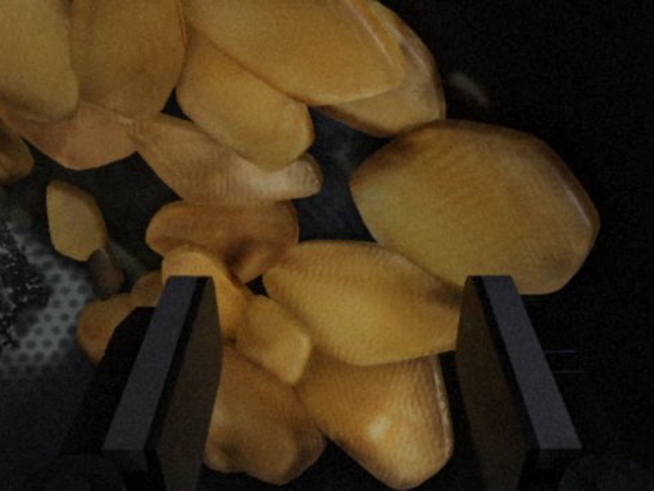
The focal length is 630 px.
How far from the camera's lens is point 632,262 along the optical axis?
0.146 meters

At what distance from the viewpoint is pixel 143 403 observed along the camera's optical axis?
3.19 inches

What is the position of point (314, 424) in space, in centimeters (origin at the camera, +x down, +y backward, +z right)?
(7.1, -24.8, -0.5)

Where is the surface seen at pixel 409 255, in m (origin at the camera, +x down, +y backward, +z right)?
(0.003, -0.202, 0.027)

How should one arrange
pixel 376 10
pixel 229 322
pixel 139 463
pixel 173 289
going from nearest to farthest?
pixel 139 463 < pixel 173 289 < pixel 376 10 < pixel 229 322

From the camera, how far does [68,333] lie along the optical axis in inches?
10.56

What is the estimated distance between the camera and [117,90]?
0.641 ft

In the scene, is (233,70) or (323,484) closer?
(233,70)

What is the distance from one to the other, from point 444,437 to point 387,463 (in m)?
0.027

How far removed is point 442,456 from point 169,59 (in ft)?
0.513

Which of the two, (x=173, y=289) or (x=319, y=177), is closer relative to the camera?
(x=173, y=289)

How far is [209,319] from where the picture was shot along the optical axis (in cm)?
10.4

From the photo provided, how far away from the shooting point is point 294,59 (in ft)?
0.539

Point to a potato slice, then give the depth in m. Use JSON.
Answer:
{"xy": [72, 225], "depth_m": 0.241}

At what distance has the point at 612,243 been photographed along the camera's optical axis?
0.149 metres

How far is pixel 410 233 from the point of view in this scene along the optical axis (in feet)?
0.637

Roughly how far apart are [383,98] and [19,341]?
19.1 cm
